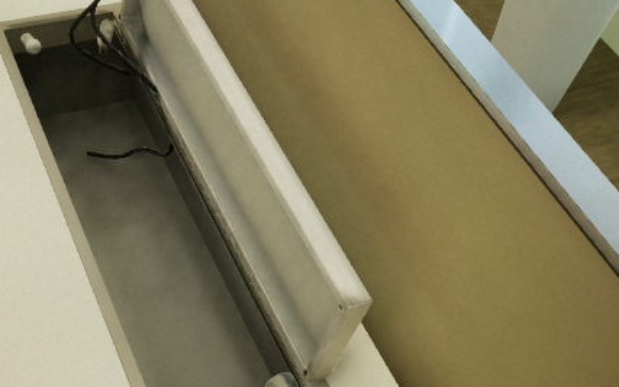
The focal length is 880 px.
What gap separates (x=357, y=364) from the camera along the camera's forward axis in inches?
27.57

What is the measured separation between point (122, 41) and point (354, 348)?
1.380 feet

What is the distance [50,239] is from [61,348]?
0.338 feet

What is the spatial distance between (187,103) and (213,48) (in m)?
0.091

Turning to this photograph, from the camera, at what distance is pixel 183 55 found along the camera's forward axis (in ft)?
2.710

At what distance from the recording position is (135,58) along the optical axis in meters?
0.892

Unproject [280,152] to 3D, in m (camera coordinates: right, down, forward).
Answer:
(-0.023, -0.032, 0.694)

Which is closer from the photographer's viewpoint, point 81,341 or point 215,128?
point 81,341

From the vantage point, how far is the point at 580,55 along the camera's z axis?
6.283 ft

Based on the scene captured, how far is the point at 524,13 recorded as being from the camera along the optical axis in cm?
186.6

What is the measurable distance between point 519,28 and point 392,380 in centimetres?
135.4

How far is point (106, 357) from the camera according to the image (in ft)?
2.191

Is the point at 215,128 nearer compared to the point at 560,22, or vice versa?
the point at 215,128

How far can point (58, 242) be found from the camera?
72.7 cm

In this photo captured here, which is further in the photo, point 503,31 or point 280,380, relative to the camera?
point 503,31

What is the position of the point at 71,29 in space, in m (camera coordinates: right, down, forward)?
(-0.227, -0.156, 0.837)

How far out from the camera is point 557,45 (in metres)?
1.873
